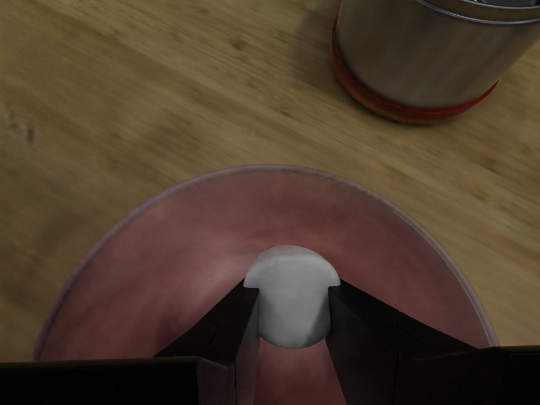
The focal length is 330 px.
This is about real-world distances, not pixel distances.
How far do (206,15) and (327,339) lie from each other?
0.808ft

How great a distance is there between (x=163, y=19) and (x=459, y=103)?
215 mm

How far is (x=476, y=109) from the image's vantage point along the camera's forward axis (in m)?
0.225

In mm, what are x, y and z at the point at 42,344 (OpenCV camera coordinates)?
(-60, 37, 86)

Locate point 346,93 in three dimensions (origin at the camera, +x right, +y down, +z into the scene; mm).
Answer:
(53, -75, 226)

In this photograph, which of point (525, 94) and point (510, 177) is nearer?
point (510, 177)

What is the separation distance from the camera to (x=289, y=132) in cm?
21.4

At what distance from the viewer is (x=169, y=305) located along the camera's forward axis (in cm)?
16.1

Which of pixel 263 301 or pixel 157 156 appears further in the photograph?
pixel 157 156

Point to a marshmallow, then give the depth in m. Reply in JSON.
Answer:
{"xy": [297, 271], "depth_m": 0.094}

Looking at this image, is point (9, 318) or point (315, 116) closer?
point (9, 318)

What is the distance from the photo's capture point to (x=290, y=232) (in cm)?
16.0

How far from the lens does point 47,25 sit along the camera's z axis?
240mm

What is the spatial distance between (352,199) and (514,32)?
0.119 metres

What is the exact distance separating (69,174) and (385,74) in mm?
198

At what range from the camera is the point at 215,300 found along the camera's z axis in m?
0.169

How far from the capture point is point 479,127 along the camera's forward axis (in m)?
0.220

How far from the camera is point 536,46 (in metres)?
0.247
